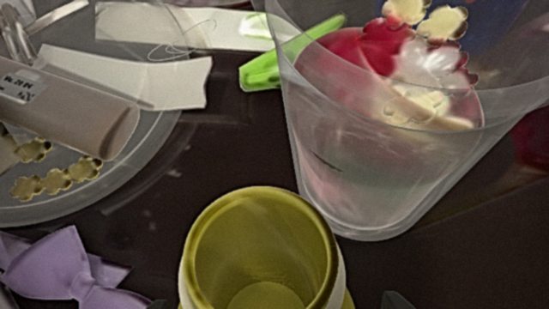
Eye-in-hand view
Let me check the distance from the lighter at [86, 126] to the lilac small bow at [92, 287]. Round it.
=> About 2 inches, straight-line.
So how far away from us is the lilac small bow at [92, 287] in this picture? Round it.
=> 6 inches.
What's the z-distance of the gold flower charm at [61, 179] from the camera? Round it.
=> Roughly 7 inches.
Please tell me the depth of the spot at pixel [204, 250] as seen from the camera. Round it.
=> 4 inches from the camera.
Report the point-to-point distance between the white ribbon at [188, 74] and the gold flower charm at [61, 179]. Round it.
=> I'd say 2 inches.
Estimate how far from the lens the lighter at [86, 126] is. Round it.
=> 7 inches, roughly.
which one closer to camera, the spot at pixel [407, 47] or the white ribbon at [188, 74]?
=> Should be the spot at pixel [407, 47].
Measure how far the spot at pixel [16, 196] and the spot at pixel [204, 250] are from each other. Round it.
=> Straight line: 4 inches.
